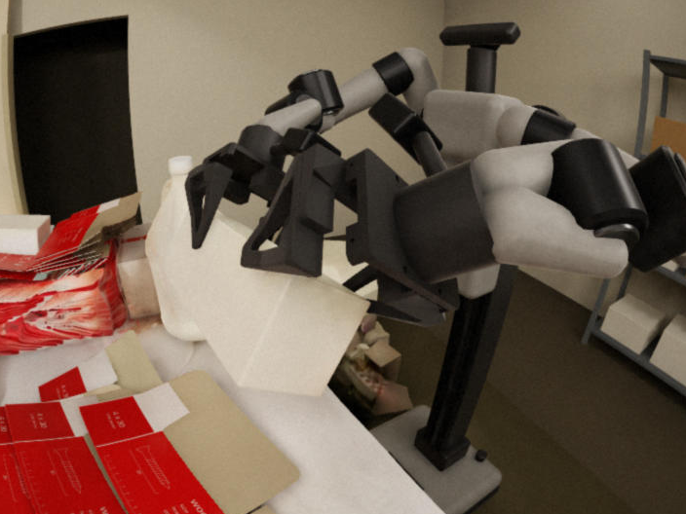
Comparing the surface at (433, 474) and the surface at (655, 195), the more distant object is the surface at (433, 474).
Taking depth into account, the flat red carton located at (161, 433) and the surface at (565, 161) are 49.1 centimeters apart.
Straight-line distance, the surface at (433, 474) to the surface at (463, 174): 122.7 centimeters.
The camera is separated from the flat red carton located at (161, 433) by 39.1 centimeters.
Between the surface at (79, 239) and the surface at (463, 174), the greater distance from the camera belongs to the surface at (79, 239).
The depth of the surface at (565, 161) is 16.4 centimeters.
